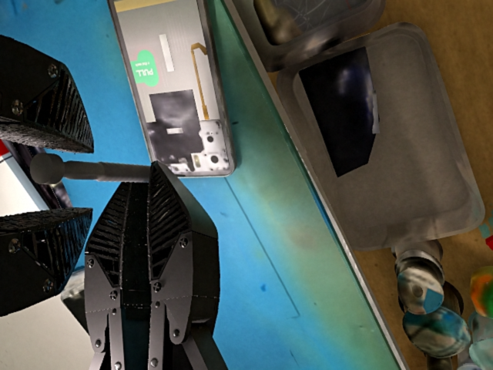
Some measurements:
Alignment to the short metallic cylinder located at [414, 281], two components please: lateral and vertical.
[A] right by 8.1 in / down by 3.2 in [B] left by 8.1 in / down by 3.2 in [C] right by 8.1 in / up by 3.2 in [D] left by 8.1 in / up by 3.2 in
-> [A] right by 8.1 in / down by 3.2 in
Alignment to the spot at [159, 13], two components please: lateral and vertical.
[A] right by 0.5 in / up by 4.3 in [B] right by 0.5 in / down by 4.3 in
-> [A] right by 0.5 in / up by 4.3 in
Alignment to the spot at [174, 210], two components please: lateral and vertical.
[A] left by 1.5 in / down by 0.6 in [B] right by 1.5 in / down by 0.6 in
-> [B] right by 1.5 in / down by 0.6 in
Alignment to the spot at [306, 58], two components please: lateral and vertical.
[A] left by 4.4 in / up by 3.7 in [B] left by 4.4 in / down by 3.7 in [C] right by 4.4 in / down by 3.7 in [D] right by 4.4 in / up by 3.7 in
-> [D] right by 4.4 in / up by 3.7 in
How far ahead of your fingertips is the spot at [174, 210], counting only the way the gripper faces?
[A] 1.8 in [B] 0.8 in
-> [B] 0.8 in
What's the camera depth reading for the spot at [159, 13]?
[A] 26.8 in [B] 10.7 in [C] 17.0 in
-> [B] 10.7 in
